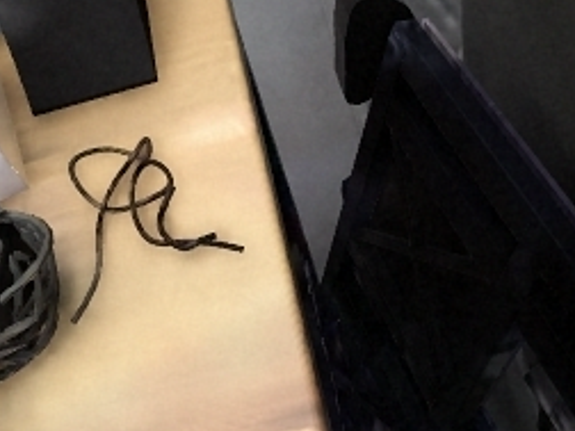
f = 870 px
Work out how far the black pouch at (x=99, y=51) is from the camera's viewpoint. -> about 0.540 m
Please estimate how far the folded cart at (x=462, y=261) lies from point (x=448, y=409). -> about 0.171 m
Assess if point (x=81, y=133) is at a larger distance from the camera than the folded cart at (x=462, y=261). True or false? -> false
